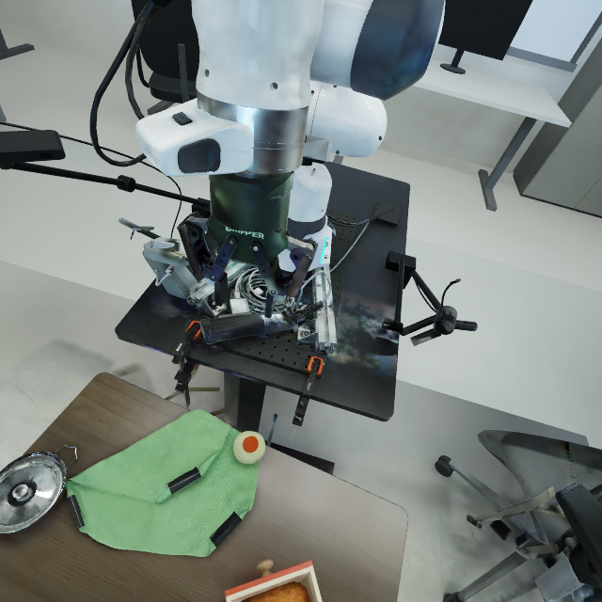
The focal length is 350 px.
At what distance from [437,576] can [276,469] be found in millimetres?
949

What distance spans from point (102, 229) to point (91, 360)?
2.789ft

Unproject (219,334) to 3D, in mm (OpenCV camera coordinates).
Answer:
(-164, 67, 701)

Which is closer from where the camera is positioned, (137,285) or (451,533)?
(451,533)

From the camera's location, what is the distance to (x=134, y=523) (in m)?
0.530

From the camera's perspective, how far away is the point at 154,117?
0.864 ft

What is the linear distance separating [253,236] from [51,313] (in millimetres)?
1606

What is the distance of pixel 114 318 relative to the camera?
158.1 cm

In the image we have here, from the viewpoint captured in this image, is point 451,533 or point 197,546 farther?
point 451,533

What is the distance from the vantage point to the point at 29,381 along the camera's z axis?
133.7 centimetres

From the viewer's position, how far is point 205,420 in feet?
2.108

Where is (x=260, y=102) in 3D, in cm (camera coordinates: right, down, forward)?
(-2.8, -13.5, 23.8)

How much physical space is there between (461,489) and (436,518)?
0.531ft

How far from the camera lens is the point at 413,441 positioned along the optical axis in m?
1.435

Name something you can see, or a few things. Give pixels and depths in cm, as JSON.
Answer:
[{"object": "wooden box", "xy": [245, 590], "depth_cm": 43.0}, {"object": "steel pot lid", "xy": [25, 505], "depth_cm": 49.6}, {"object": "green cloth", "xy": [143, 499], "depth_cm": 55.0}]

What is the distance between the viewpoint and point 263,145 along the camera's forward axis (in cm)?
25.6

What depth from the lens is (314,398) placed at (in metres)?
0.704

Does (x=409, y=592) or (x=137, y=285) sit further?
(x=137, y=285)
